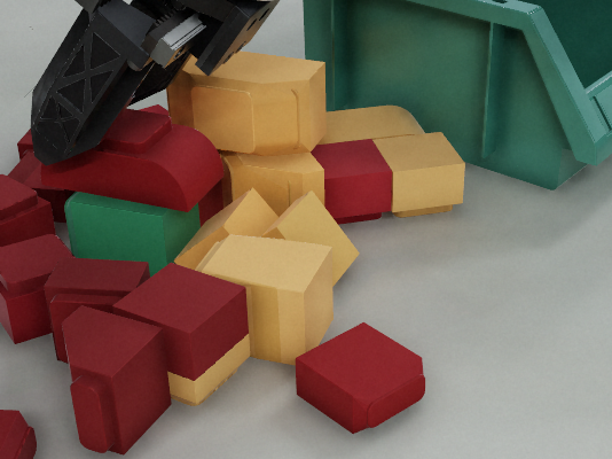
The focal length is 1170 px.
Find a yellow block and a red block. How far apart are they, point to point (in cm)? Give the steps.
Yellow block: at (430, 180), depth ≈ 48.9 cm
Red block: at (371, 370), depth ≈ 38.5 cm
Offset in the image plane ≈ 8.0 cm
Depth offset = 48.9 - 38.5 = 10.4 cm
Total distance = sqrt(offset in the image plane^2 + depth offset^2) = sqrt(8.0^2 + 10.4^2) = 13.1 cm
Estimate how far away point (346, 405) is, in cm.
37.8
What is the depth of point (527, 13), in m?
0.475
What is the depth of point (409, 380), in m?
0.385
